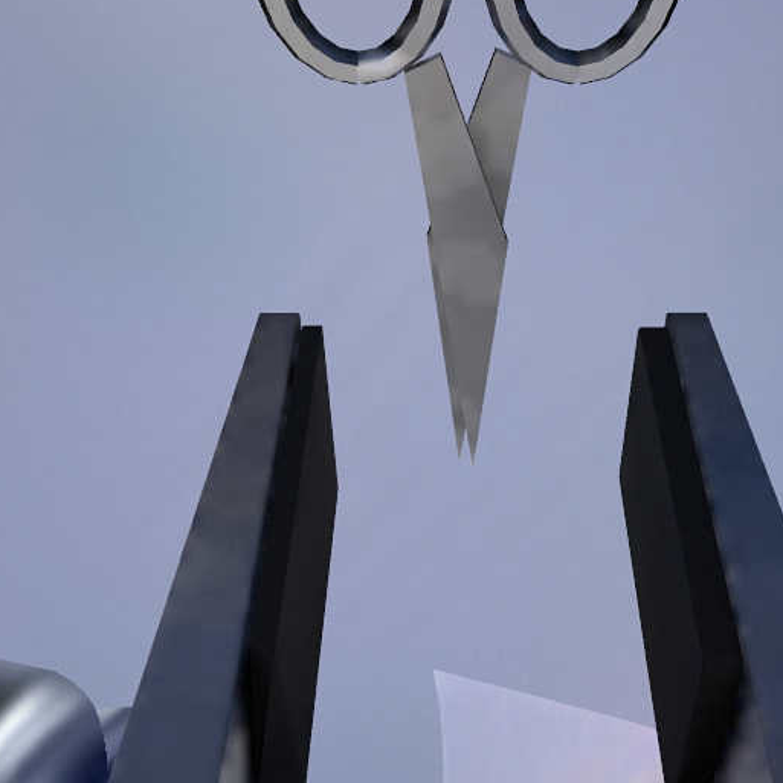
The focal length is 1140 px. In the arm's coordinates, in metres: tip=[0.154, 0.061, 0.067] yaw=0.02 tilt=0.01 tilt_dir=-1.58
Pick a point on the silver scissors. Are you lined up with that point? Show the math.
Silver scissors: pixel (481, 165)
Going straight down, the gripper lands at: (479, 269)
Error right in the image ≈ 0.000 m
Error up in the image ≈ 0.014 m
Image right, in the arm's axes = (cos(yaw), sin(yaw)) = (cos(0.02), sin(0.02)) = (1.000, 0.020)
Image up, in the arm's axes = (-sin(yaw), cos(yaw)) = (-0.020, 1.000)
Move = error right × image right + error up × image up = 0.000 × (1.000, 0.020) + 0.014 × (-0.020, 1.000) = (0.000, 0.014) m
Target = tip + move = (0.154, 0.061) + (0.000, 0.014) = (0.154, 0.075) m
Length of the move = √(0.000² + 0.014²) = 0.014 m
Lined up (within 0.02 m)? 0.014 < 0.02, so yes
